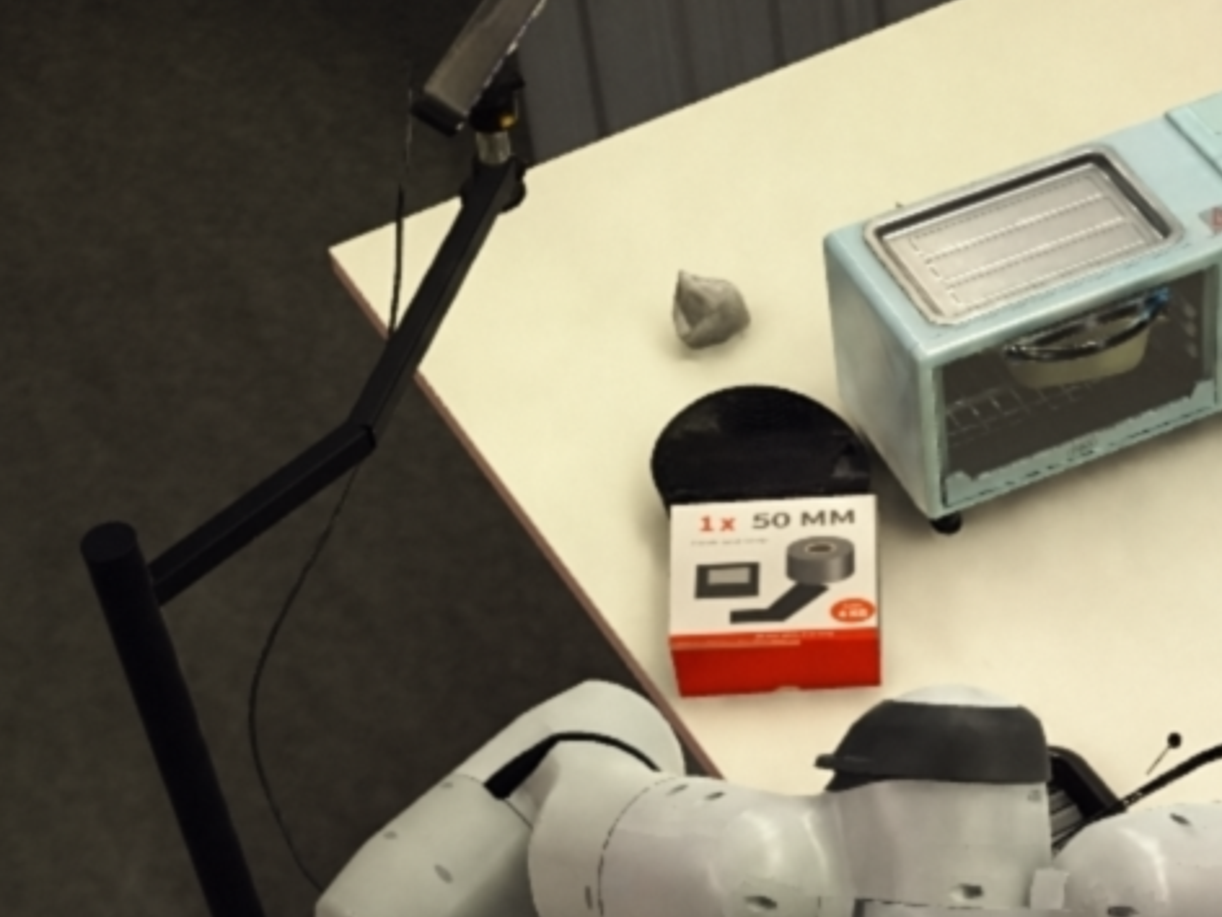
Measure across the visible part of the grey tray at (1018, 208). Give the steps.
Real size ≈ 22.9 cm
Edges: (893, 279), (1149, 187)
Size in the image = √((1149 − 893)² + (279 − 187)²) = 272 px
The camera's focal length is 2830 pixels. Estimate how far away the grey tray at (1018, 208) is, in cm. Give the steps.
Distance from the camera = focal length × real size ÷ size in the image = 2830 × 22.9 ÷ 272 = 238.3 cm
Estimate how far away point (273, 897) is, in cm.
310.8
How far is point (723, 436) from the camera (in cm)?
234.8
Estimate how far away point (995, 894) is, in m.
1.429
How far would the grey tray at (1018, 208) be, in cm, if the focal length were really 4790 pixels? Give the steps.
Distance from the camera = focal length × real size ÷ size in the image = 4790 × 22.9 ÷ 272 = 403.3 cm
